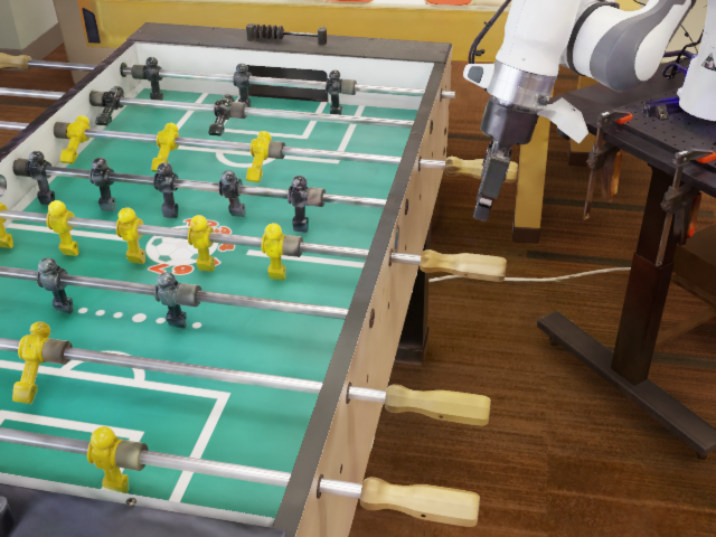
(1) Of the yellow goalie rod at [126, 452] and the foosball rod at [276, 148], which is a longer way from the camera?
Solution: foosball rod
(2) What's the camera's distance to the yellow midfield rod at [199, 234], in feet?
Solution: 4.4
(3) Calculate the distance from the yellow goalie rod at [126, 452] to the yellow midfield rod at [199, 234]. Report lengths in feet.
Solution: 1.5
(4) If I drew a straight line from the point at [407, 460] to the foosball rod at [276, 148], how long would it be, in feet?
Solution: 2.9
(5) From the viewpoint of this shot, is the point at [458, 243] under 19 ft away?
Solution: Yes.
